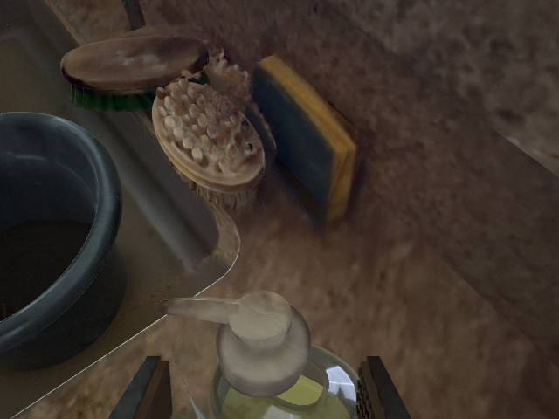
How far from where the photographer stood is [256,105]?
0.366m

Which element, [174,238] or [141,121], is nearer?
[141,121]

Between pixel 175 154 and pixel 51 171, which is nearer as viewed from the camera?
pixel 175 154

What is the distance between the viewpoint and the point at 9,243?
426 mm

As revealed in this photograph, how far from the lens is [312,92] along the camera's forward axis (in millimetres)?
331

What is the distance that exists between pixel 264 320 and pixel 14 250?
0.372 metres

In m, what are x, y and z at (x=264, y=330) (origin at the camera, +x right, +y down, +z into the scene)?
(-0.004, 0.035, 0.135)

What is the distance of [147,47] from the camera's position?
38.6 cm

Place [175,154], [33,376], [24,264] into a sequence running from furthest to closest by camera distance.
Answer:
[24,264], [33,376], [175,154]

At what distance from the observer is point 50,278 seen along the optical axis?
15.97 inches

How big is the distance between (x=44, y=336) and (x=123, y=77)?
21.0 cm

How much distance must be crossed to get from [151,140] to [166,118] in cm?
11.6

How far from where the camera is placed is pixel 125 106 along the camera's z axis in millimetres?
394

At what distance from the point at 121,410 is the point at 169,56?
0.317 metres

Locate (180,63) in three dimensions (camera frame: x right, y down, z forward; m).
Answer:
(-0.081, -0.120, 0.377)

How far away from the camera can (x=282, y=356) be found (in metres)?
0.151

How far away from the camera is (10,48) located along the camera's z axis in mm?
619
